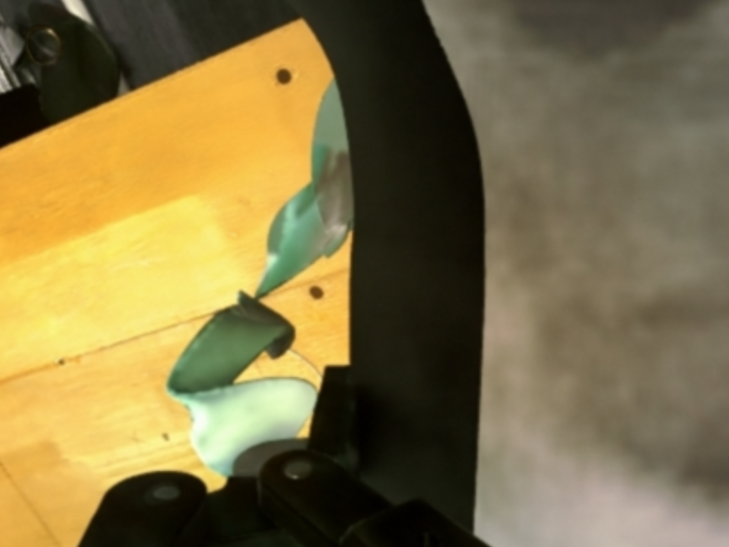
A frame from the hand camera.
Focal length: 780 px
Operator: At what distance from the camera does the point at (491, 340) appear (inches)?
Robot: 5.0
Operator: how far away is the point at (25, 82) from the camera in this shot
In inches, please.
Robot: 54.9
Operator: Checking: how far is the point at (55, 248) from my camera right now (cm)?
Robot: 51.2
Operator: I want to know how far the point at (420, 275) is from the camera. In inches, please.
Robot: 5.2
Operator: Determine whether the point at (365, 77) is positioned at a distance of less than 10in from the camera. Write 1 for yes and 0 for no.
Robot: 1
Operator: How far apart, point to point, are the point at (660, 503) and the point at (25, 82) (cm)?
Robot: 147.2
